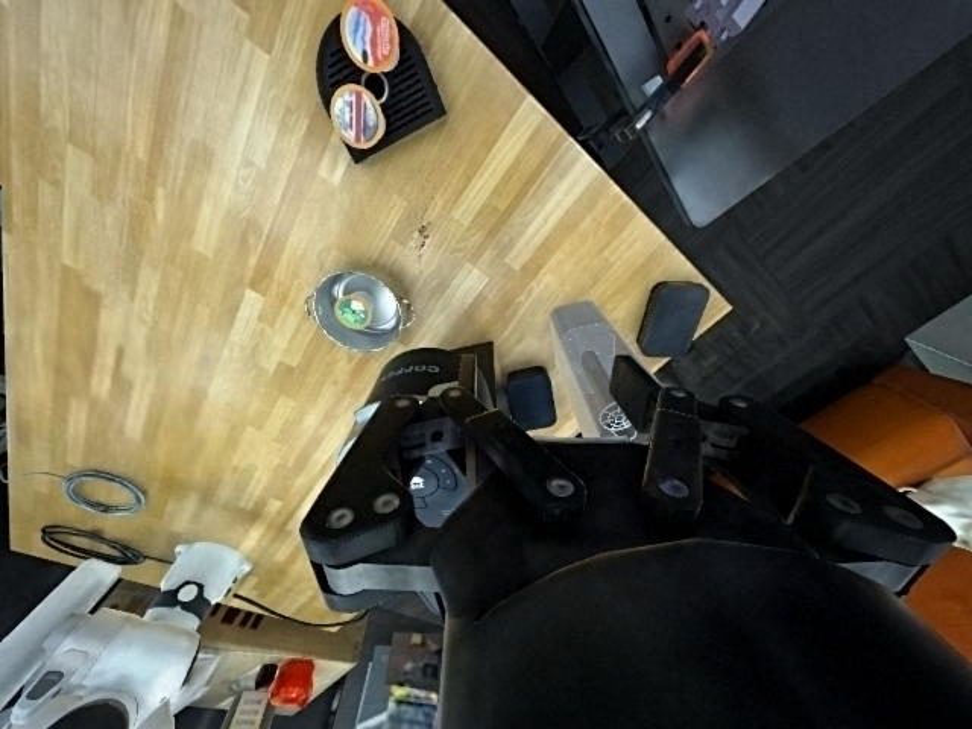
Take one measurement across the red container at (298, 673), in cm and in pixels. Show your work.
Actual span: about 11.5 cm
Edge pixels: (275, 680), (312, 683)
Apparent span = sqrt((312 - 275)^2 + (683 - 680)^2) = 37 px
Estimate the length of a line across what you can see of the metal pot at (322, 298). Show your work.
Actual span: about 12.5 cm
Edge pixels: (328, 275), (394, 340)
Apparent span = sqrt((394 - 328)^2 + (340 - 275)^2) = 93 px
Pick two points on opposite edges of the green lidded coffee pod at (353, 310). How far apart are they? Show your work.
Actual span: about 5.4 cm
Edge pixels: (334, 310), (372, 310)
Apparent span = 372 - 334 = 38 px
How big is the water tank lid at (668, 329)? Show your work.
Actual span: about 12.4 cm
Edge pixels: (660, 358), (683, 281)
Apparent span = sqrt((683 - 660)^2 + (358 - 281)^2) = 80 px
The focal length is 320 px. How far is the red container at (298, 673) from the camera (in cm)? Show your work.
Distance = focal length * actual span / apparent span = 320 * 11.5 / 37 = 99.5 cm
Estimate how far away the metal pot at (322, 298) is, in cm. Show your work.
Distance = focal length * actual span / apparent span = 320 * 12.5 / 93 = 43.0 cm
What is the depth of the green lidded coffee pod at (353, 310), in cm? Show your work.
Distance = focal length * actual span / apparent span = 320 * 5.4 / 38 = 45.5 cm
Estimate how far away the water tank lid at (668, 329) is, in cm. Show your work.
Distance = focal length * actual span / apparent span = 320 * 12.4 / 80 = 49.6 cm
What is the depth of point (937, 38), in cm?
33.9
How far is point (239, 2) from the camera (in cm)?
32.7
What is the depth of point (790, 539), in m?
0.069
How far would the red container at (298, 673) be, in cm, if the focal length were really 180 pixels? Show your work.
Distance = focal length * actual span / apparent span = 180 * 11.5 / 37 = 55.9 cm
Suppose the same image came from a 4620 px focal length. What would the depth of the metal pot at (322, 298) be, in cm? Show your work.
Distance = focal length * actual span / apparent span = 4620 * 12.5 / 93 = 621.0 cm
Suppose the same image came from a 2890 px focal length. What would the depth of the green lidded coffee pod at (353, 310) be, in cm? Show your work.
Distance = focal length * actual span / apparent span = 2890 * 5.4 / 38 = 410.7 cm
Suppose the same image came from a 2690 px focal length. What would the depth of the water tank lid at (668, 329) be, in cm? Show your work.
Distance = focal length * actual span / apparent span = 2690 * 12.4 / 80 = 416.9 cm
